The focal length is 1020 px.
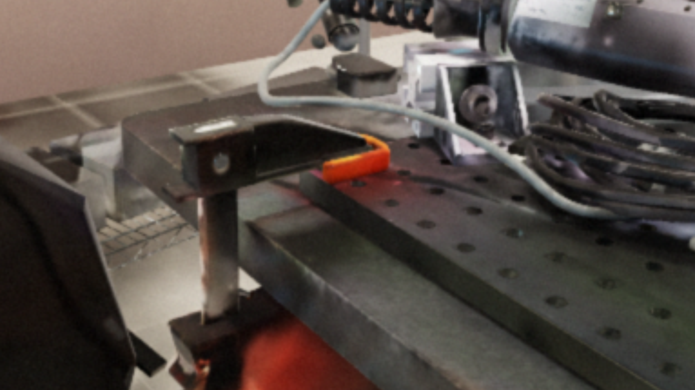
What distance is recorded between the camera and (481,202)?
447mm

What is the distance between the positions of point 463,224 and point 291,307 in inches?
3.17

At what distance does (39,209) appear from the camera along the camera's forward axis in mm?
1284

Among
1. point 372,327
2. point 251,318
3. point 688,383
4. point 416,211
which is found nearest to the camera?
point 688,383

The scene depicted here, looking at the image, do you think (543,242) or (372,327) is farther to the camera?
(543,242)

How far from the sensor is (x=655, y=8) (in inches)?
18.23

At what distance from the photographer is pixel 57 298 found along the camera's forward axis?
1.292m

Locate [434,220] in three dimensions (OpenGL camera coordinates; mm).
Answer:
(36, -11, -429)

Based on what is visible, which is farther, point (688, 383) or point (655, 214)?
point (655, 214)

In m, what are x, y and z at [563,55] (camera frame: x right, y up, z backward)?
(0.103, 0.066, -0.482)

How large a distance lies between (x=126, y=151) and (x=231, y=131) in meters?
0.159

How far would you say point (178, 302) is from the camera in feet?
5.963

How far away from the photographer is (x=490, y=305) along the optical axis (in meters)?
0.380

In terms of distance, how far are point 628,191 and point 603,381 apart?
9.9cm

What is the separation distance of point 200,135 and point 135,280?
151.0 cm

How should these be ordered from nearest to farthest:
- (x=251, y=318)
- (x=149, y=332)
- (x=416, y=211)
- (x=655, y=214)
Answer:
(x=655, y=214)
(x=416, y=211)
(x=251, y=318)
(x=149, y=332)

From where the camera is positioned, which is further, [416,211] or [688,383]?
[416,211]

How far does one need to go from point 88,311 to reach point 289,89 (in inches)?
30.43

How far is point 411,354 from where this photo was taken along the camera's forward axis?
360mm

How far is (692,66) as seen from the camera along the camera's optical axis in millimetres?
456

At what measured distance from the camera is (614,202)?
16.27 inches

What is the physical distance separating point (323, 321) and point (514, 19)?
0.594ft

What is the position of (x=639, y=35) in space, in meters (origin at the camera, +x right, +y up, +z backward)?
(0.134, 0.073, -0.465)
